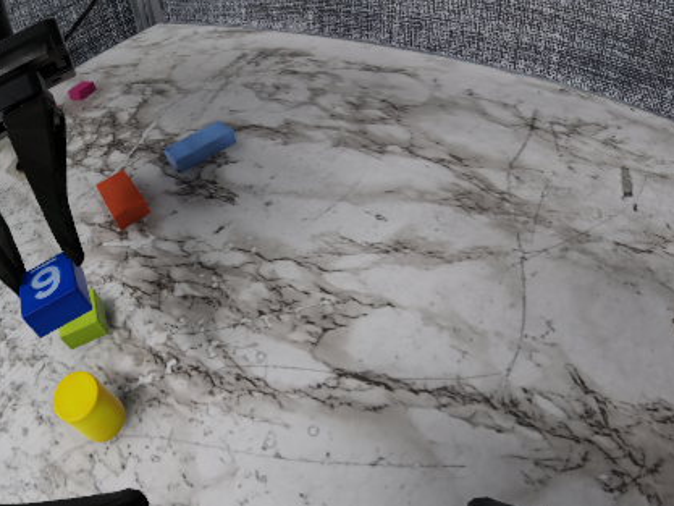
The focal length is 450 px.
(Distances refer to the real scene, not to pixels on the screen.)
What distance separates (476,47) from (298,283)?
0.399 meters

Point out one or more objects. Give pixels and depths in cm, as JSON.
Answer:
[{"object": "orange-red block", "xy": [122, 189], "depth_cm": 33.6}, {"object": "yellow cylinder", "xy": [81, 409], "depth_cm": 18.9}, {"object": "dark blue block", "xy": [49, 298], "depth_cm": 16.0}, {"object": "light blue block", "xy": [207, 143], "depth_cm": 37.0}]

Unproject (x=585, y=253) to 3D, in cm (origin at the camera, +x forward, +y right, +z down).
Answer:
(26.4, 16.5, 0.2)

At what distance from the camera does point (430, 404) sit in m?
0.212

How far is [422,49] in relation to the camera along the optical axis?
535 mm

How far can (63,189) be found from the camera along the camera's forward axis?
0.607 feet

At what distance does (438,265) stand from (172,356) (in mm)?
170

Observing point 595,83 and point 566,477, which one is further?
point 595,83

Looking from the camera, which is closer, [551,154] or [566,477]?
[566,477]

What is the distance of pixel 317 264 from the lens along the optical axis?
283 millimetres

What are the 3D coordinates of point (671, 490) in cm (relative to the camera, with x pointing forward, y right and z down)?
(15.5, 16.3, 12.2)

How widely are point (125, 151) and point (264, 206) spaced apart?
0.192 meters

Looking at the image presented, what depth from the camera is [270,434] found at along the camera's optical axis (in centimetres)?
21.0

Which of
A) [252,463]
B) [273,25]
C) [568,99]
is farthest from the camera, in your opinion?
[273,25]

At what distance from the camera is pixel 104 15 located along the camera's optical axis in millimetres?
700

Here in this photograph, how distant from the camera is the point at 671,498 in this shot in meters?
0.153

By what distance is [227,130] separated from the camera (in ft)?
1.251

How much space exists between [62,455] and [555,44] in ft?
1.923
